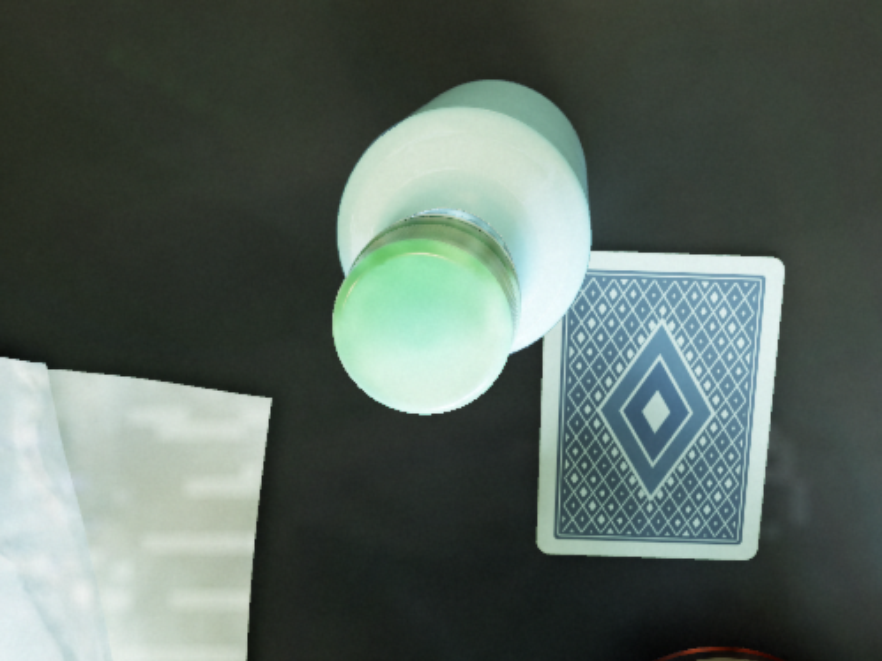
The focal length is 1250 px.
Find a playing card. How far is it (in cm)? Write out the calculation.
Location: (677, 350)
Endpoints: (654, 556), (665, 252)
Apparent span = √((665 − 654)² + (556 − 252)²) = 304 px
Physical span ≈ 8.7 cm
Distance = focal length × physical span ÷ apparent span = 1250 × 8.7 ÷ 304 = 35.8 cm
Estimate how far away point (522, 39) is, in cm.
31.6
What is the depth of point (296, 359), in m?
0.343
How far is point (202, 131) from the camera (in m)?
0.323
